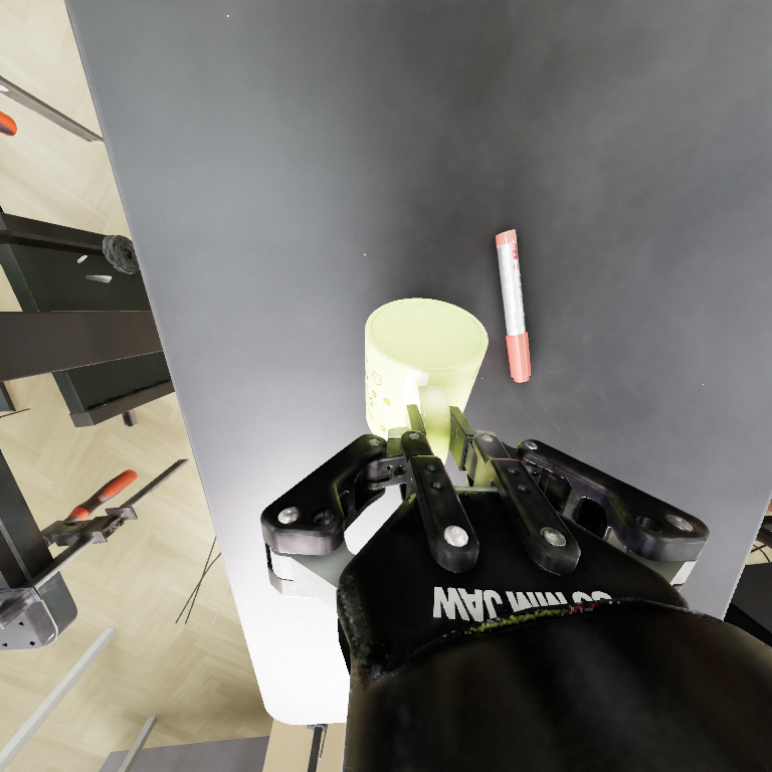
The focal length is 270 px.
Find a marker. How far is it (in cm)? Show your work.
Pixel: (507, 278)
Endpoints: (505, 232), (515, 334)
Size in the image = √((515 − 505)² + (334 − 232)²) = 102 px
Physical size ≈ 9.0 cm
Distance from the camera = focal length × physical size ÷ size in the image = 270 × 9.0 ÷ 102 = 23.8 cm
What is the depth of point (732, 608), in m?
1.16
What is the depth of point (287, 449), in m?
0.30
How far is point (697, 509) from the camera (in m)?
0.34
